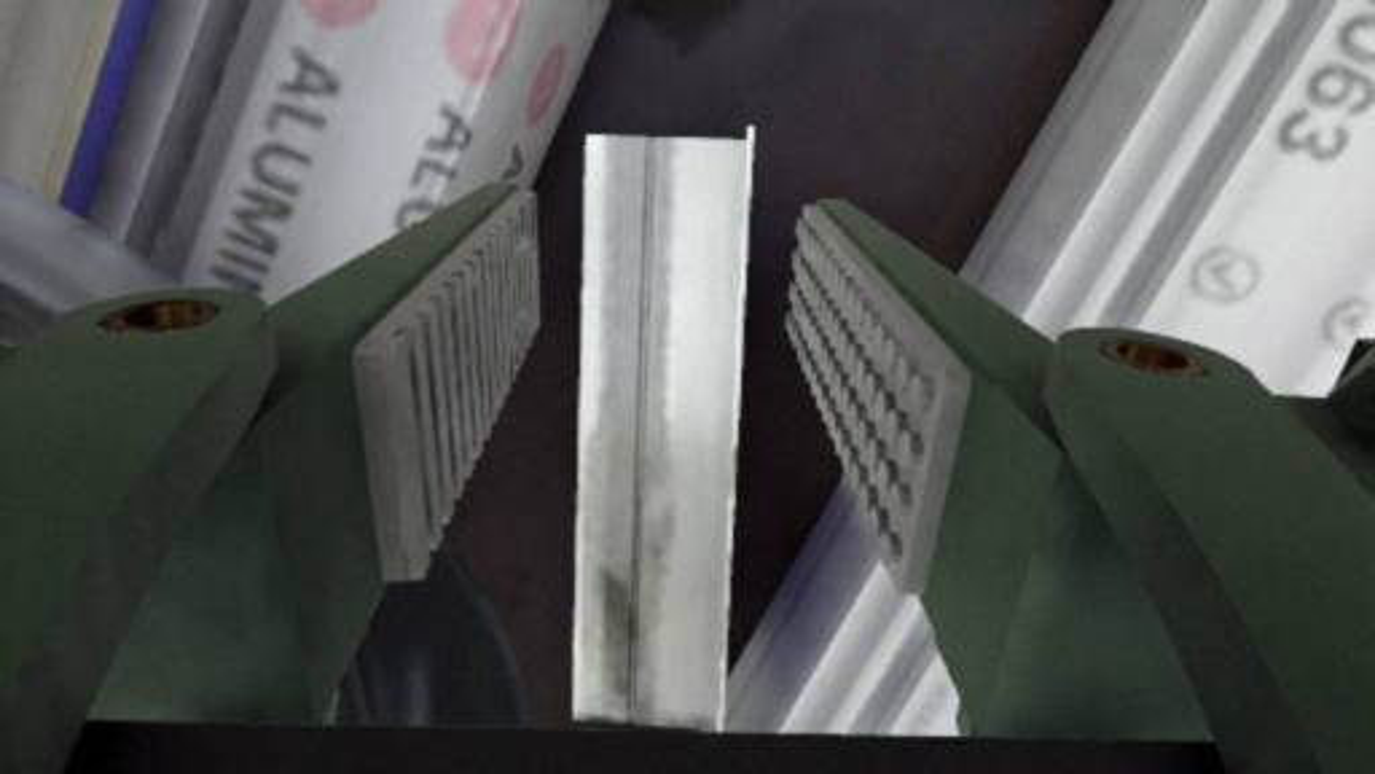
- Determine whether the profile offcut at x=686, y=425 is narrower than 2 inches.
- Yes
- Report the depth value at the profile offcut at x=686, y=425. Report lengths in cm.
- 14.3 centimetres
